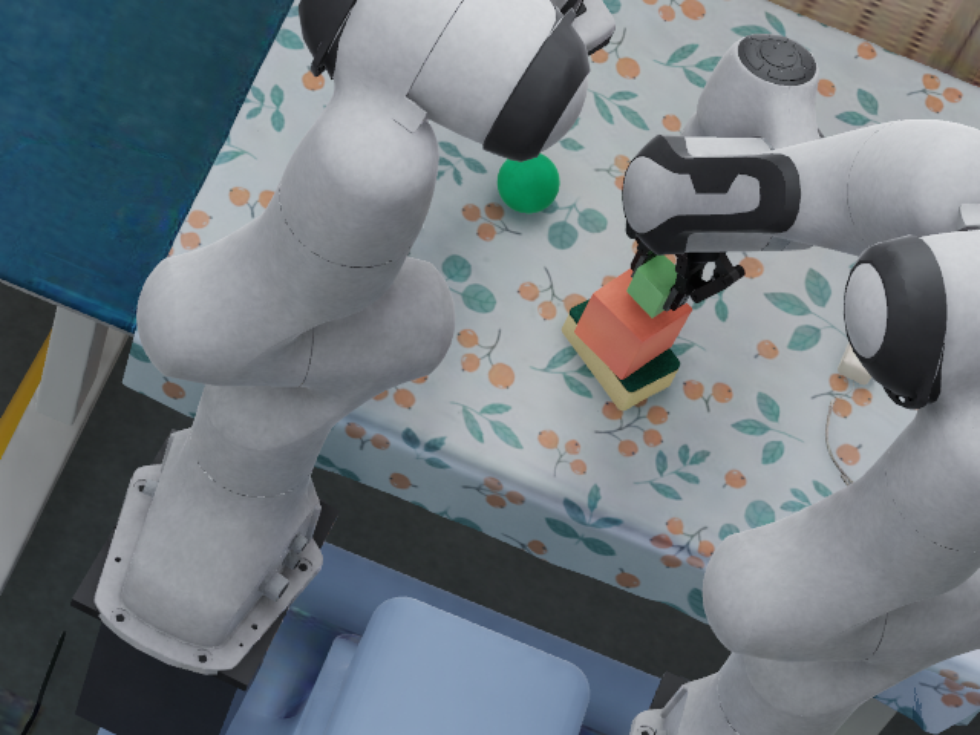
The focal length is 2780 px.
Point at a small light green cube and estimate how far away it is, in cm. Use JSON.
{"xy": [653, 288], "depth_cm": 258.8}
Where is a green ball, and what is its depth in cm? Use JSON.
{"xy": [539, 187], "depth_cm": 274.5}
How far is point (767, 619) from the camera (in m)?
2.153
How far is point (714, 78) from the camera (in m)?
2.368
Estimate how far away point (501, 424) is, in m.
2.642
